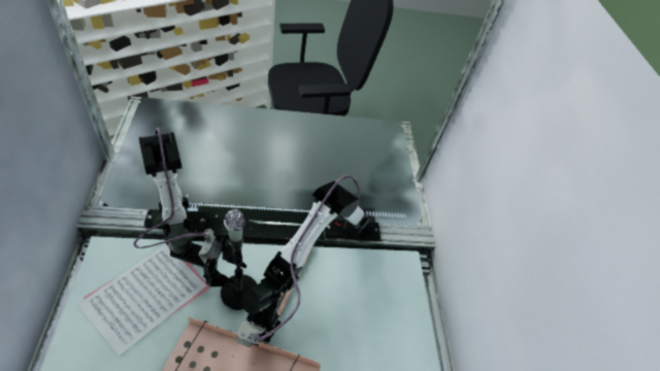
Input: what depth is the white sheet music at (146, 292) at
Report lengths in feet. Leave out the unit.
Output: 4.3
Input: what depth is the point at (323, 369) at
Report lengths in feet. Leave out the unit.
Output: 4.0
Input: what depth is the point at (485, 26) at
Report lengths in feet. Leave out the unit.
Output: 4.0
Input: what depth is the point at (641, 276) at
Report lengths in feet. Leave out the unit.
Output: 2.3
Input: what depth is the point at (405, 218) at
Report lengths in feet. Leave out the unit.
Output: 5.3
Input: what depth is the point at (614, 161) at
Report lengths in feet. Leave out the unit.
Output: 2.6
